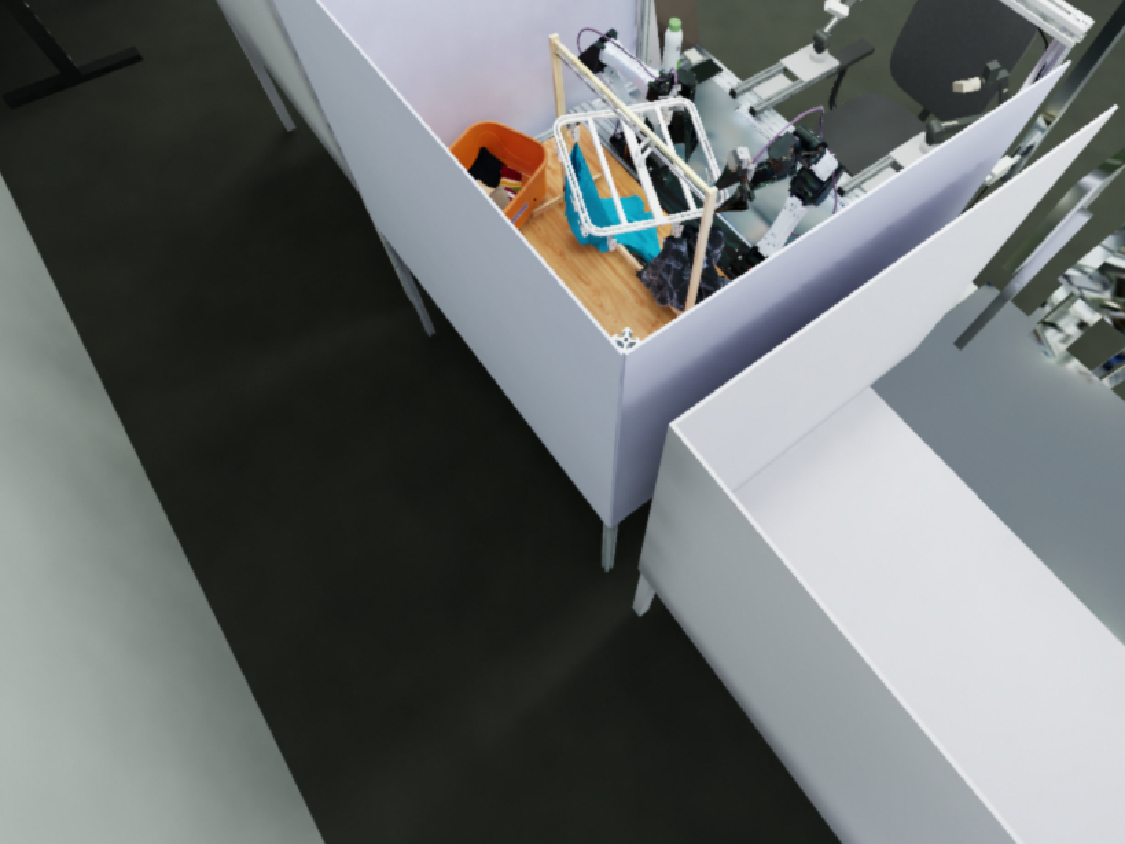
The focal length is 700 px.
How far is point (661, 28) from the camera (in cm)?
248.0
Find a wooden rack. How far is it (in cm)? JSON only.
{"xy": [555, 63], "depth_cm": 176.9}
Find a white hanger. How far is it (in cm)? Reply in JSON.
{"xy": [562, 153], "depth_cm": 166.8}
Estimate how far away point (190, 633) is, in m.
2.070
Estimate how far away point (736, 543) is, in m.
0.952
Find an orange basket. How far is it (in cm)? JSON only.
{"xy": [493, 135], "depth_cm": 218.7}
